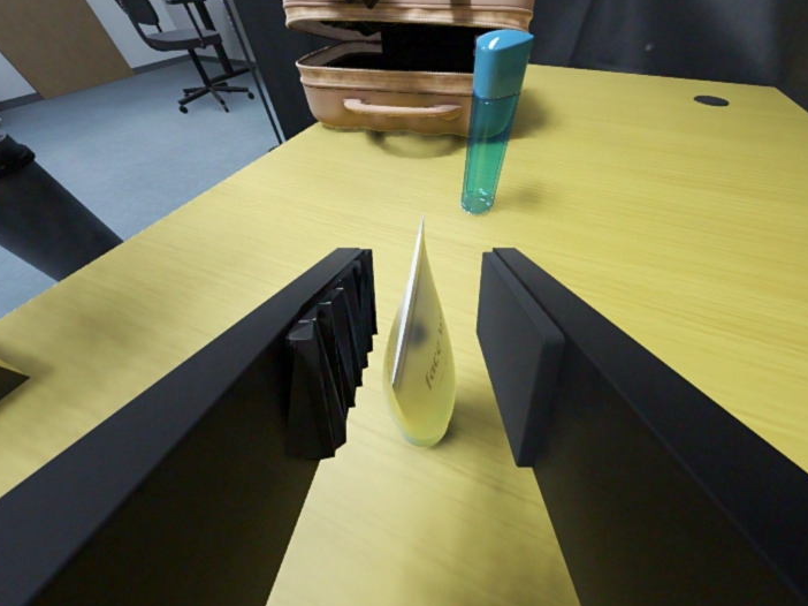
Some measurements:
How far away from the fingertips is the translucent bottle at (480, 153)? I need it in centimetres. Tell me briefly.
Something like 20.7 centimetres.
What would it take, sideways and vertically, for the arm to point at the surface at (48, 309)? I need it in centimetres. Tell me briefly.
Move 29.6 centimetres to the left and 6.3 centimetres down to align with the surface at (48, 309).
Suppose you drive the end effector forward by 30 centimetres. Would you still come up short of the surface at (48, 309)? Yes or no?
no
